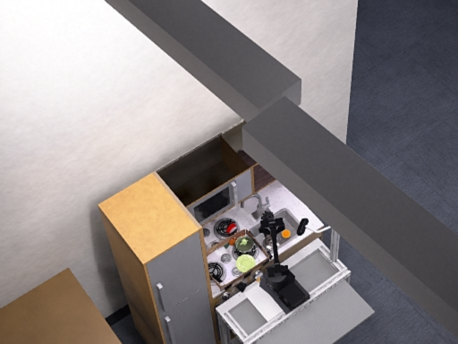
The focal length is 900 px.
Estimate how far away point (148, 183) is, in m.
3.893
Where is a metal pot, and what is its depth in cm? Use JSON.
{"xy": [245, 247], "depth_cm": 437.6}
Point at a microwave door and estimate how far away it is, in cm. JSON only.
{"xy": [209, 205], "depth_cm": 392.3}
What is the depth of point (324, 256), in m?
4.355
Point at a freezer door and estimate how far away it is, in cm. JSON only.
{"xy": [180, 281], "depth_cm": 395.1}
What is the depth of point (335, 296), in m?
4.237
